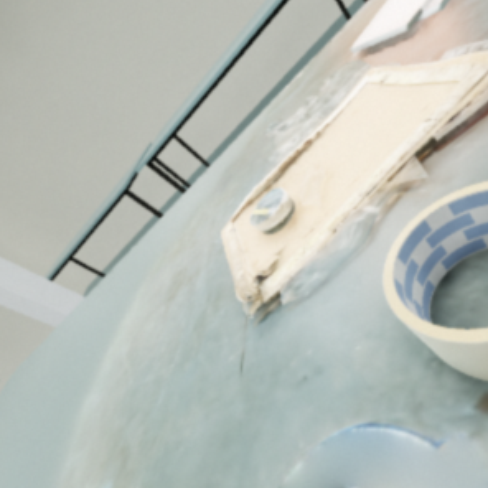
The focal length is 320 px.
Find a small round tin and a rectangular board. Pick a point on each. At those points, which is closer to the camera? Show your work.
Small round tin: pixel (271, 197), depth ≈ 38.6 cm
Rectangular board: pixel (345, 197), depth ≈ 30.4 cm
Compare the depths: 30.4 < 38.6
Closer: rectangular board
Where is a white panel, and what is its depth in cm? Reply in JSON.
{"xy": [406, 14], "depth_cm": 42.4}
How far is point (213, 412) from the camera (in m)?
0.284
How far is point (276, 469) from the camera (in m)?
0.209
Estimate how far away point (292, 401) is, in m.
0.229
